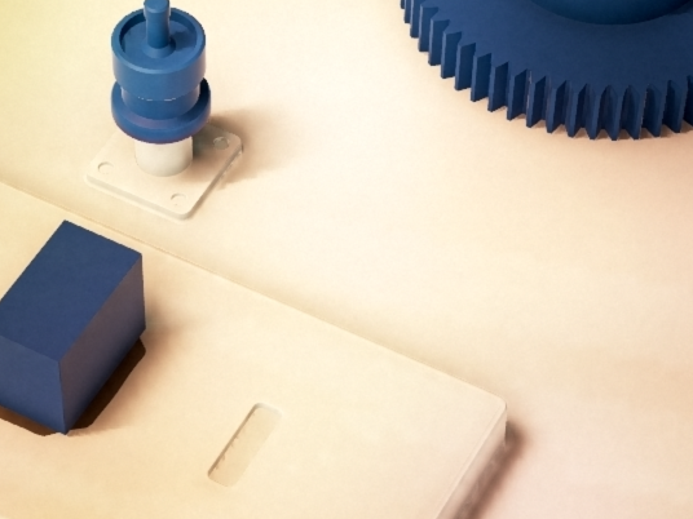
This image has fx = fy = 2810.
1. Range to the blue stepped cylinder at <158, 105> in cm? A rough figure will do.
40 cm
2. distance from camera to the blue rectangular block at <48, 315> in cm? A rough figure will do.
36 cm
3. Can you estimate how far the blue rectangular block at <48, 315> is from the blue stepped cylinder at <158, 105> in cm? A rough figure will do.
5 cm
4. Find out if point <292, 261> is farther than 93 cm from the camera
(yes/no)
no
5. the depth at point <60, 491> in cm? A rough figure will do.
37 cm
